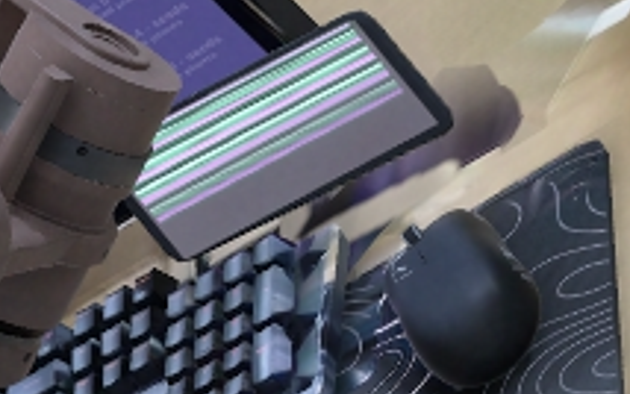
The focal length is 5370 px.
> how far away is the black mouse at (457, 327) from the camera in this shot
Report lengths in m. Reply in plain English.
I'd say 2.37 m.
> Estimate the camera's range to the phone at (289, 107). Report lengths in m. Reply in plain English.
Looks like 2.51 m.
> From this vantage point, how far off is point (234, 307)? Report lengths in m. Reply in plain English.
It's about 2.49 m away.
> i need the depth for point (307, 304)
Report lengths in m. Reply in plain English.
2.48 m.
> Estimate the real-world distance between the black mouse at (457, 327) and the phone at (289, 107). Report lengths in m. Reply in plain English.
About 0.19 m apart.
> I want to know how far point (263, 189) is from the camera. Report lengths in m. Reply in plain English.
Estimated at 2.52 m.
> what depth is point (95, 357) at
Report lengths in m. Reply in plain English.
Close to 2.55 m.
